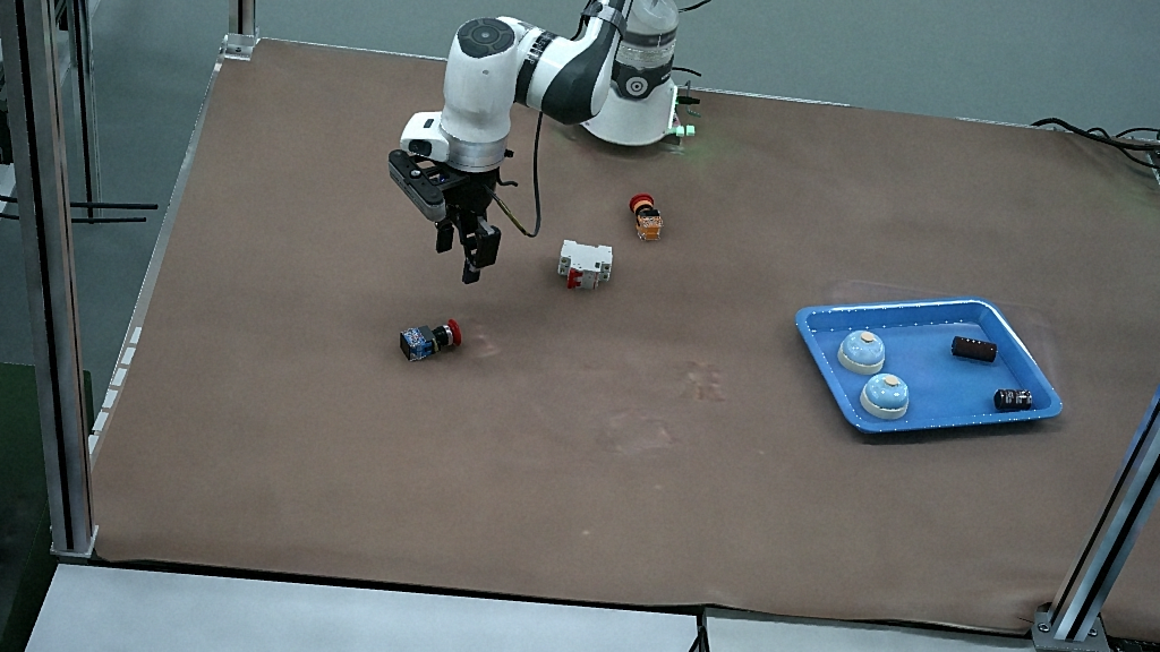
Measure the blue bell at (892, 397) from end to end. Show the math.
Actual size ~ 6.7 cm
Edge pixels: (863, 388), (908, 403)
Apparent size = sqrt((908 - 863)**2 + (403 - 388)**2) = 47 px
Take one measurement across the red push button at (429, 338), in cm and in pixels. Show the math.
Actual size ~ 8.5 cm
Edge pixels: (401, 348), (459, 328)
Apparent size = sqrt((459 - 401)**2 + (348 - 328)**2) = 61 px
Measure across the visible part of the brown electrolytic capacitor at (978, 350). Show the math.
Actual size ~ 6.4 cm
Edge pixels: (951, 345), (995, 353)
Apparent size = sqrt((995 - 951)**2 + (353 - 345)**2) = 45 px
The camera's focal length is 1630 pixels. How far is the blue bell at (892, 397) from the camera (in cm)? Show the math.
Depth = focal length * actual size / apparent size = 1630 * 6.7 / 47 = 232.4 cm
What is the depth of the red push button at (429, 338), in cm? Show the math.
Depth = focal length * actual size / apparent size = 1630 * 8.5 / 61 = 227.1 cm
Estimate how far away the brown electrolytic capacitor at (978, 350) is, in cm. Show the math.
Depth = focal length * actual size / apparent size = 1630 * 6.4 / 45 = 231.8 cm
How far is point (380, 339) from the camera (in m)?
2.270
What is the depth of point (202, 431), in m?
2.086
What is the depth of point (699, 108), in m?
2.852
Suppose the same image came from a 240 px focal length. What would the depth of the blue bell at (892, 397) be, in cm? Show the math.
Depth = focal length * actual size / apparent size = 240 * 6.7 / 47 = 34.2 cm
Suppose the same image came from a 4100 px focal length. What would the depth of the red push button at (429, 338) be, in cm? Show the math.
Depth = focal length * actual size / apparent size = 4100 * 8.5 / 61 = 571.3 cm
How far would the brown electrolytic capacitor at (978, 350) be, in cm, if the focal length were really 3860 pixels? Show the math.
Depth = focal length * actual size / apparent size = 3860 * 6.4 / 45 = 549.0 cm
